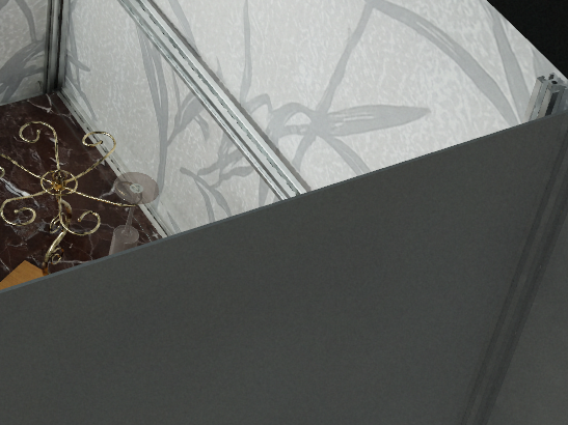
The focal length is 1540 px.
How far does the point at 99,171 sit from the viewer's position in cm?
288.9

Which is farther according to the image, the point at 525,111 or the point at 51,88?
the point at 51,88

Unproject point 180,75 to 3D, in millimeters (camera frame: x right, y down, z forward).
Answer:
(-171, -227, 2539)

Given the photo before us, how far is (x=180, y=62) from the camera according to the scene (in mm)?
2527

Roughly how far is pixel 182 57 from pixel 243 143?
216mm

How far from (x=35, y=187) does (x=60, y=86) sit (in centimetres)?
32.1

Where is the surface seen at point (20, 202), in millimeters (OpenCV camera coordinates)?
(-480, -18, 2799)

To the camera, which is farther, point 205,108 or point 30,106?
point 30,106

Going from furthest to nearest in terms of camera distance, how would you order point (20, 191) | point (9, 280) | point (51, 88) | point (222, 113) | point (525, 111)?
point (51, 88), point (20, 191), point (9, 280), point (222, 113), point (525, 111)

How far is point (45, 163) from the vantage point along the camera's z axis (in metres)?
2.883

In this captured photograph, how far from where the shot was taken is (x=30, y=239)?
2.735 metres

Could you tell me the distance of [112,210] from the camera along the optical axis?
281.9cm

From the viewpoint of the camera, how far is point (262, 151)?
241.2 cm

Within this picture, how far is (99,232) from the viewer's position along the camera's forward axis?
2.773 metres

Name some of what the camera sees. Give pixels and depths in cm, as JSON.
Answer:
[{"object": "wine glass rack", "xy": [21, 273], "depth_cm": 264.6}, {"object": "clear wine glass", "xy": [127, 183], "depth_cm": 239.1}]

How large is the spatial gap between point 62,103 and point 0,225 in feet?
1.189

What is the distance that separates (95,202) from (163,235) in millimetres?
141

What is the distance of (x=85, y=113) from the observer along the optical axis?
302.7 cm
